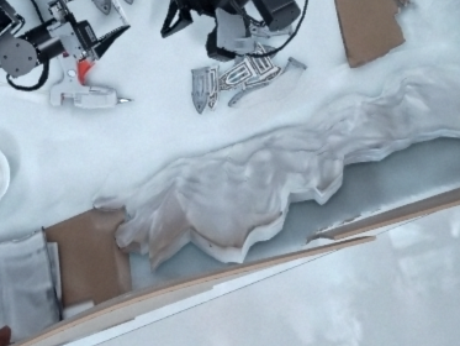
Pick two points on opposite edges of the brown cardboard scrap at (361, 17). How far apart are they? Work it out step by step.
Actual span ~ 10.6 cm
Edges: (339, 23), (399, 9)
Apparent span = sqrt((399 - 339)**2 + (23 - 9)**2) = 62 px
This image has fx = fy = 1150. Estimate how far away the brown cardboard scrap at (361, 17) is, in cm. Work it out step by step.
Depth = focal length * actual span / apparent span = 1150 * 10.6 / 62 = 196.6 cm
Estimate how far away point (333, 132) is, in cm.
189.6
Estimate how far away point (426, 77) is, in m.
1.93
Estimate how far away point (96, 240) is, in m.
1.94
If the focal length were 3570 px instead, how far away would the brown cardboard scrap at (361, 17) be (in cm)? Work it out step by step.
Depth = focal length * actual span / apparent span = 3570 * 10.6 / 62 = 610.4 cm
